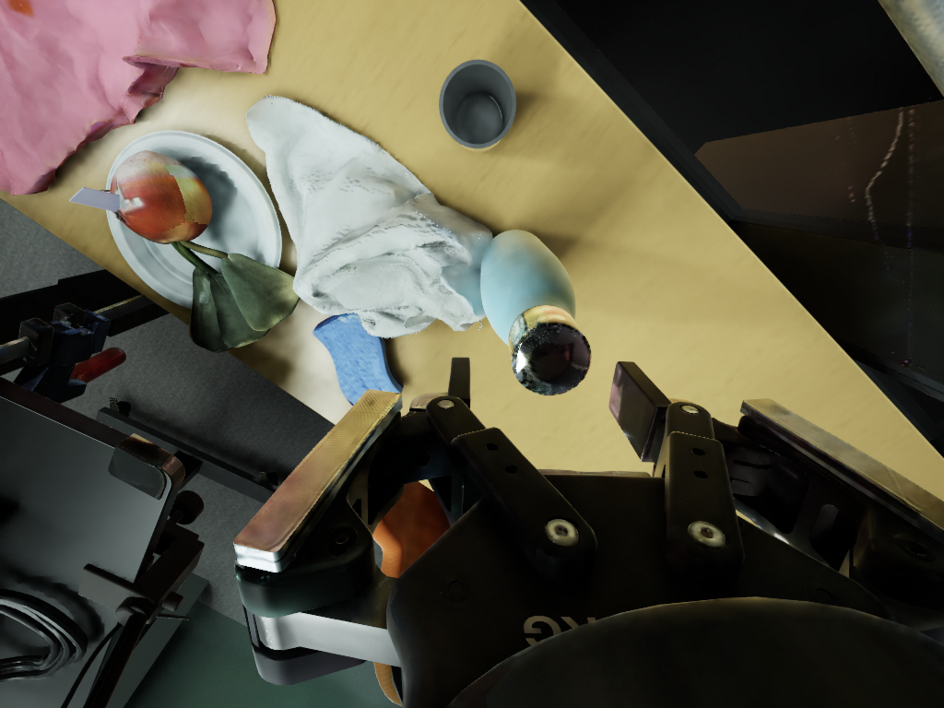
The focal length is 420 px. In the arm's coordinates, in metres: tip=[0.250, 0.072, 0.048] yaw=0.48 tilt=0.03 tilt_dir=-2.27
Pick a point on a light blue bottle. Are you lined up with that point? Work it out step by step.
Light blue bottle: pixel (518, 281)
Where the gripper would land: (533, 359)
Error right in the image ≈ -0.003 m
Error up in the image ≈ 0.020 m
Image right, in the arm's axes = (cos(yaw), sin(yaw)) = (cos(0.48), sin(0.48)) = (0.887, 0.462)
Image up, in the arm's axes = (-sin(yaw), cos(yaw)) = (-0.462, 0.887)
Move = error right · image right + error up · image up = -0.003 · (0.887, 0.462) + 0.020 · (-0.462, 0.887) = (-0.012, 0.016) m
New position = tip + move = (0.250, 0.072) + (-0.012, 0.016) = (0.238, 0.088) m
Length of the move = √((-0.012)² + 0.016²) = 0.02000 m
Lined up (within 0.02 m)? 0.02000 ≥ 0.02, so no
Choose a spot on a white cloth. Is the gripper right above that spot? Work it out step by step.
White cloth: pixel (384, 258)
Where the gripper would land: (533, 359)
Error right in the image ≈ -0.114 m
Error up in the image ≈ 0.006 m
Image right, in the arm's axes = (cos(yaw), sin(yaw)) = (cos(0.48), sin(0.48)) = (0.887, 0.462)
Image up, in the arm's axes = (-sin(yaw), cos(yaw)) = (-0.462, 0.887)
Move = error right · image right + error up · image up = -0.114 · (0.887, 0.462) + 0.006 · (-0.462, 0.887) = (-0.104, -0.047) m
New position = tip + move = (0.250, 0.072) + (-0.104, -0.047) = (0.146, 0.025) m
Length of the move = √((-0.104)² + (-0.047)²) = 0.114 m
Lined up (within 0.02 m)? 0.114 ≥ 0.02, so no
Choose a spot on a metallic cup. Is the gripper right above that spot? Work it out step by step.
Metallic cup: pixel (484, 88)
Where the gripper would land: (533, 359)
Error right in the image ≈ -0.029 m
Error up in the image ≈ 0.150 m
Image right, in the arm's axes = (cos(yaw), sin(yaw)) = (cos(0.48), sin(0.48)) = (0.887, 0.462)
Image up, in the arm's axes = (-sin(yaw), cos(yaw)) = (-0.462, 0.887)
Move = error right · image right + error up · image up = -0.029 · (0.887, 0.462) + 0.150 · (-0.462, 0.887) = (-0.095, 0.120) m
New position = tip + move = (0.250, 0.072) + (-0.095, 0.120) = (0.155, 0.192) m
Length of the move = √((-0.095)² + 0.120²) = 0.153 m
Lined up (within 0.02 m)? 0.153 ≥ 0.02, so no
